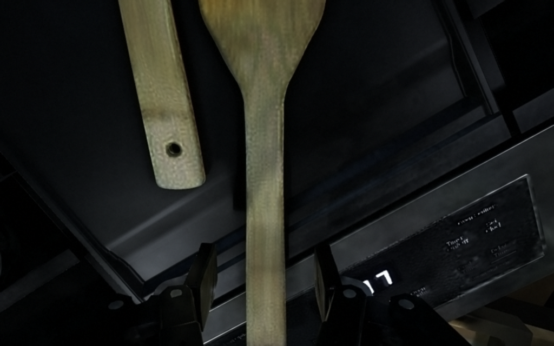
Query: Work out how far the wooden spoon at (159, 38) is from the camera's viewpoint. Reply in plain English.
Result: Seen from the camera, the wooden spoon at (159, 38) lies at a depth of 157 mm.
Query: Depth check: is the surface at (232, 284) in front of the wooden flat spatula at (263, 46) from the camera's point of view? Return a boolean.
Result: False
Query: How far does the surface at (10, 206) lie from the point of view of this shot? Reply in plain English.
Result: The camera depth at the surface at (10, 206) is 241 mm.
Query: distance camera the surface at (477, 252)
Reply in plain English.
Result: From where the picture was taken, the surface at (477, 252) is about 233 mm away.
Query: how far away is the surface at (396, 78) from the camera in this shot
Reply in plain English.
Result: Relative to the camera, the surface at (396, 78) sits at a depth of 172 mm.
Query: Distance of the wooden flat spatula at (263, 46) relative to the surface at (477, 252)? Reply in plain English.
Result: The estimated distance from the wooden flat spatula at (263, 46) to the surface at (477, 252) is 197 mm.
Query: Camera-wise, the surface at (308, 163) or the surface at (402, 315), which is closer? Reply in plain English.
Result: For the surface at (308, 163) versus the surface at (402, 315), closer to the camera is the surface at (402, 315).
